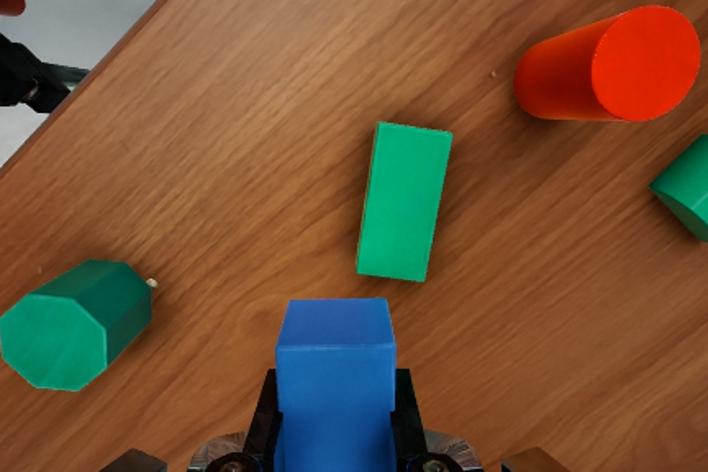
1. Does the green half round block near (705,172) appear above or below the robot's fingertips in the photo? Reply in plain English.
The green half round block near (705,172) appears above the robot's fingertips in the photo.
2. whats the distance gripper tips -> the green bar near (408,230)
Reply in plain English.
Measured at the fingertips, my distance to the green bar near (408,230) is 7.2 centimetres.
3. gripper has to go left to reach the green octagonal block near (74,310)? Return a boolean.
True
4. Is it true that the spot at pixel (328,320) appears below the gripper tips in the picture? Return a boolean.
False.
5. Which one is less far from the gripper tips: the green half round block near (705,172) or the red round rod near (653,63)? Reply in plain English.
When the green half round block near (705,172) and the red round rod near (653,63) are compared by distance to the fingertips, the closer is the red round rod.
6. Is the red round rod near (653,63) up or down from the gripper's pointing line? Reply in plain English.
In gripper coordinates, the vertical direction toward the red round rod near (653,63) is up.
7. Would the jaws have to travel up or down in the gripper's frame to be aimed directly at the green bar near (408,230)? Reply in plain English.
To aim directly at the green bar near (408,230), the end effector must shift, in its own frame, up.
